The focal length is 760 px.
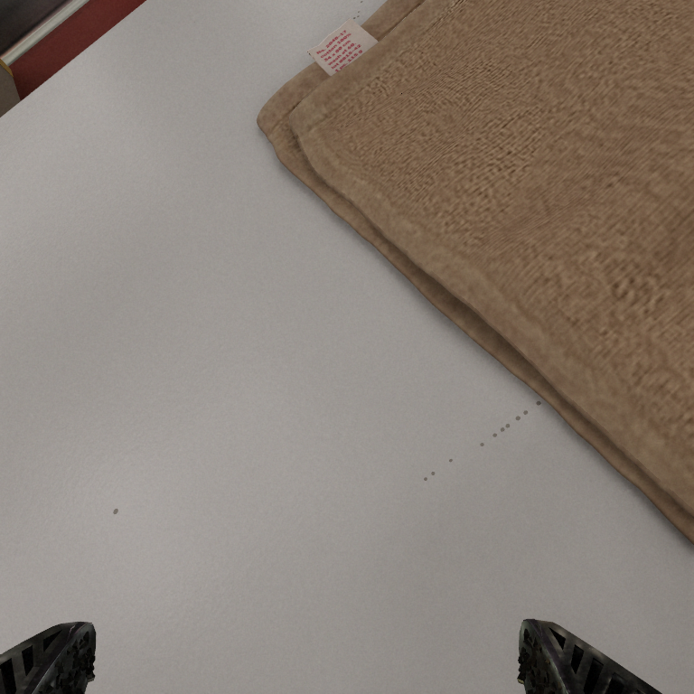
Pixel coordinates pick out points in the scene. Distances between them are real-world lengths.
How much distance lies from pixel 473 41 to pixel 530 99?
59mm

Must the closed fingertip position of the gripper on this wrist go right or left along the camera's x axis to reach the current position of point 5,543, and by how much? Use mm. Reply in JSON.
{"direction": "left", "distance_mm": 133}

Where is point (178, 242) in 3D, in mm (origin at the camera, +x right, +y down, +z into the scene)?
(-80, -50, 362)

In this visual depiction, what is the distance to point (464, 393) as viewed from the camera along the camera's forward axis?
0.253 m

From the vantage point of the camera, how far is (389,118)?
323 mm

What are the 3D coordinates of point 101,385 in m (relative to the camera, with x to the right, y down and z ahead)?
(-0.108, 0.017, 0.335)

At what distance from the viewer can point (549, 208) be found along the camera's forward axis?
25.7cm

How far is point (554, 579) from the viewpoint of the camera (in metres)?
0.211

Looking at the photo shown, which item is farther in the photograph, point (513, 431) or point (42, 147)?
point (42, 147)

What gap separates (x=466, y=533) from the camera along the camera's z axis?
0.229 metres

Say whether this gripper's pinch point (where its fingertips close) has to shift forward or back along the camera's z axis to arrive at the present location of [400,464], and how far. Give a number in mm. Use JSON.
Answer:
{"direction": "forward", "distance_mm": 127}

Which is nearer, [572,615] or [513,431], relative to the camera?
[572,615]

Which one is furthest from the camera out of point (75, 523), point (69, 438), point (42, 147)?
point (42, 147)

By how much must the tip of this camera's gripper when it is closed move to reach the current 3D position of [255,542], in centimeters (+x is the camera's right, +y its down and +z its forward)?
(-2.5, 2.8, 13.7)

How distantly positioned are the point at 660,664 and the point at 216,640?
134 mm

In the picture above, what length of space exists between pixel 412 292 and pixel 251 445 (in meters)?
0.083

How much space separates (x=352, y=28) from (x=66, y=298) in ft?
0.638

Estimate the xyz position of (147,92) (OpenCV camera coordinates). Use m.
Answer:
(-0.117, -0.149, 0.447)

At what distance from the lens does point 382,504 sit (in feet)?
0.806

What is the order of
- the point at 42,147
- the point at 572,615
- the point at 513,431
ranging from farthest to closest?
the point at 42,147
the point at 513,431
the point at 572,615

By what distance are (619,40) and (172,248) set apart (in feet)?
0.693

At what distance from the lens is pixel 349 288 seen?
29.9 centimetres

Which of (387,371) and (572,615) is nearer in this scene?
(572,615)

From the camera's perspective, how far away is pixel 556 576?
21.1 centimetres

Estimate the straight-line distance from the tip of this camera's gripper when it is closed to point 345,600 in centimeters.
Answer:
11.9

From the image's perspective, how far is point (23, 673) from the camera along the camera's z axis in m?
0.099

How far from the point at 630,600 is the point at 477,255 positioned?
11.8 cm
